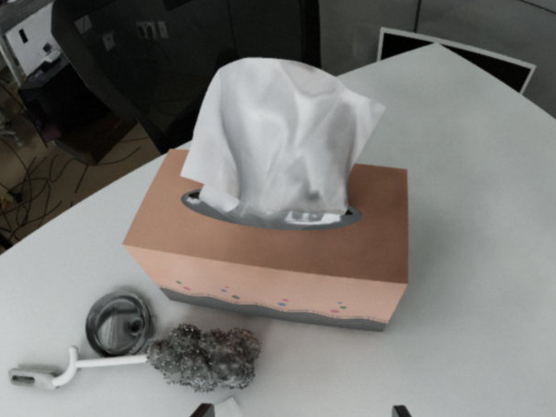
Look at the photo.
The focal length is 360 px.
Depth comparison between the orange tissue box near 257,265 and the dark grey lid near 122,316: which is farther? -> The dark grey lid
Can you measure the dark grey lid near 122,316 to the orange tissue box near 257,265 (centimeters)? -> 21 cm
In terms of distance to the camera, which is greater: the spot at 232,124 or the spot at 90,362? -> The spot at 90,362
Checking: how far is the spot at 75,348 from the spot at 180,383 (centimeters)? -> 14 cm
Less than 70 cm between the lens and the spot at 467,344? Reply YES or NO. -> YES
How far is the spot at 75,348 from where the picture was taken (centimeters)? -> 33 cm
What is the depth value of the spot at 180,383 (centimeters)? -> 30 cm
Depth estimate for the spot at 472,251, please. Use centimeters. -> 38 cm
